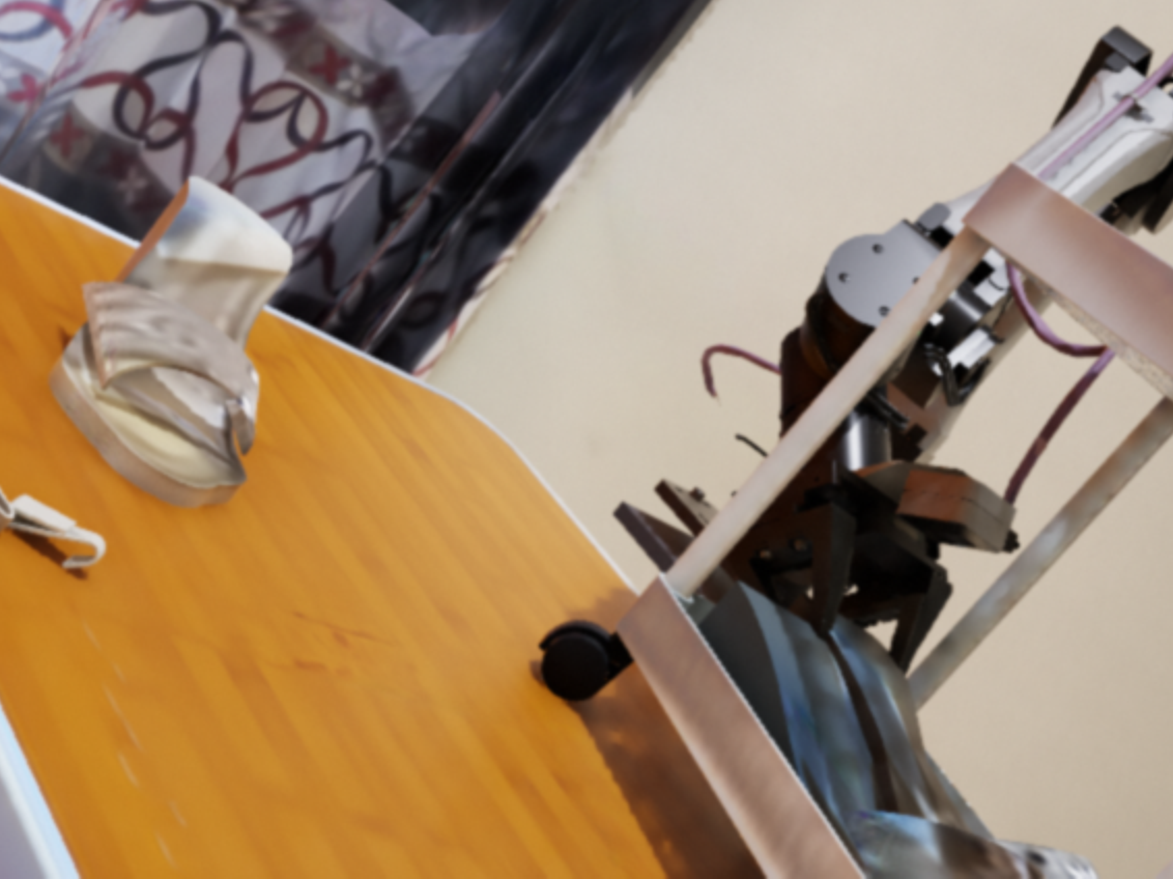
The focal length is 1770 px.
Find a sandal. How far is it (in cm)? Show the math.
Position in the image: (185, 285)
Edge pixels: (85, 303), (252, 365)
Size in the image = sqrt((252 - 85)^2 + (365 - 303)^2) = 178 px
True size ≈ 8.1 cm
Depth = focal length * true size / size in the image = 1770 * 8.1 / 178 = 80.5 cm
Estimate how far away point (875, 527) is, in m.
0.881
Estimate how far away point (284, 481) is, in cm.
85.3
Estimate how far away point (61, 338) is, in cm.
80.9
